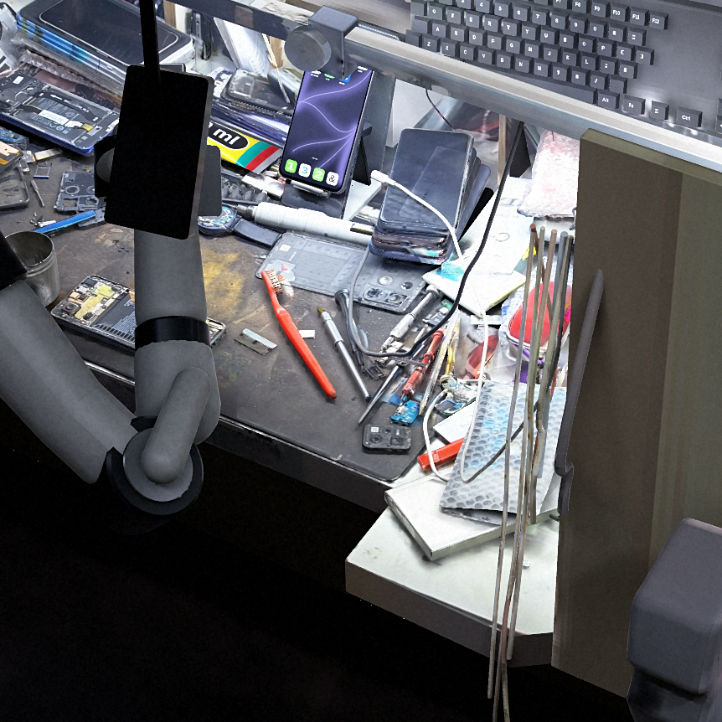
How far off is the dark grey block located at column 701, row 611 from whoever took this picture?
About 1.95 m from the camera.
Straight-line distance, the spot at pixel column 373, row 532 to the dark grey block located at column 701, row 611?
It comes to 0.44 m.
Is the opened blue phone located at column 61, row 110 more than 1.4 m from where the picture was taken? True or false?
true
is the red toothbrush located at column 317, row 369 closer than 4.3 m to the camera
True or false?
true
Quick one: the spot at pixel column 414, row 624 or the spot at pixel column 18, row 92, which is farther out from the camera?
I'd go with the spot at pixel column 414, row 624.
